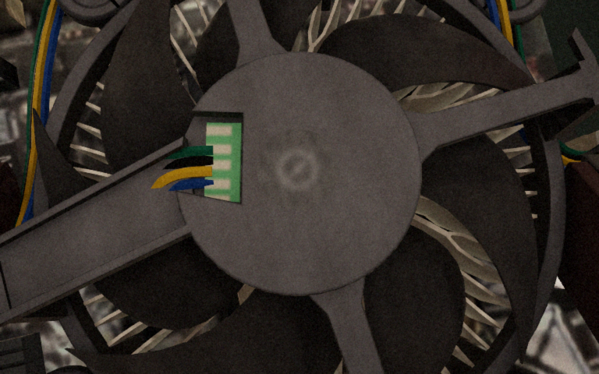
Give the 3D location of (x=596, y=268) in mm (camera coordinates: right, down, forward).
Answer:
(45, 12, 80)

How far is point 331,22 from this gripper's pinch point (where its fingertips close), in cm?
3.6

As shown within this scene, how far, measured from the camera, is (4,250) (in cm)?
6.9

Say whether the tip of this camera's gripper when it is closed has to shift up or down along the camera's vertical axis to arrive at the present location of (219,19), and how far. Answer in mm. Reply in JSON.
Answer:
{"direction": "up", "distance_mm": 32}

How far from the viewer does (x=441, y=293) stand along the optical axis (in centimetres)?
8.2

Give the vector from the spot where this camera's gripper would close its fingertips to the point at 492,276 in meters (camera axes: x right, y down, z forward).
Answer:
(0.037, 0.013, 0.002)

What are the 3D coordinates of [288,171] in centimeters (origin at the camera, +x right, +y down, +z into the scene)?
(-0.1, -0.2, 6.9)

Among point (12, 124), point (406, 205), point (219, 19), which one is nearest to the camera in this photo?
point (406, 205)

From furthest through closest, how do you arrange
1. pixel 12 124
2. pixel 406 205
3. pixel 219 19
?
1. pixel 12 124
2. pixel 219 19
3. pixel 406 205

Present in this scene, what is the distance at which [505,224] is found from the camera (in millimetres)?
78

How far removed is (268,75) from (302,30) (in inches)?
2.43

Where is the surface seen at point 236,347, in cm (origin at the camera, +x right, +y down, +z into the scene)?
(-0.9, 2.3, 7.5)

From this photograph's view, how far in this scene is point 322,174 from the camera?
0.225 ft

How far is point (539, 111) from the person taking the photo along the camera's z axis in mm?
71

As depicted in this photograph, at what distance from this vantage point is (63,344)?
118mm

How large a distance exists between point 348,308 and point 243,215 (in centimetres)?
1.8

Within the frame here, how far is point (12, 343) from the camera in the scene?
11.1 cm

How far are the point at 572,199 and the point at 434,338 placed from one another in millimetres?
33

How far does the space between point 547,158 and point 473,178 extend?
0.018m

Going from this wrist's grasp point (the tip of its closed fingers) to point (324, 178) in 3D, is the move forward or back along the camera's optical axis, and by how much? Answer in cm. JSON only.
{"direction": "back", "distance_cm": 2.5}

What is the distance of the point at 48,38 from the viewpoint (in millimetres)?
98

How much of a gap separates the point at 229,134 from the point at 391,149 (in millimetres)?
22

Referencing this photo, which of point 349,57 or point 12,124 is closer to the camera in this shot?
point 349,57

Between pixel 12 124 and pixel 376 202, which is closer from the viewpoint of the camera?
pixel 376 202

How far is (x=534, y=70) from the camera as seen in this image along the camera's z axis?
0.126 m
